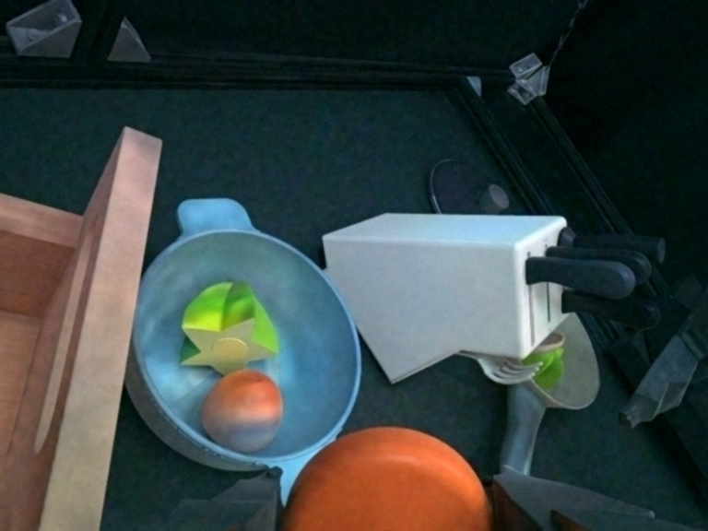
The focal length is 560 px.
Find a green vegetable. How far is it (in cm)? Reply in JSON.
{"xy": [220, 309], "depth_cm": 28.9}
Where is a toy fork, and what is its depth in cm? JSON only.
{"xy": [522, 371], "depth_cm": 32.3}
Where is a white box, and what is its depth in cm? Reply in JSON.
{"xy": [441, 260], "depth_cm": 32.0}
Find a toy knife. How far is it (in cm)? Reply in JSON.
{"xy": [613, 281], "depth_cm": 26.6}
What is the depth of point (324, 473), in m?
0.092
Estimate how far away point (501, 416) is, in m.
0.431
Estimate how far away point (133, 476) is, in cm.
25.8
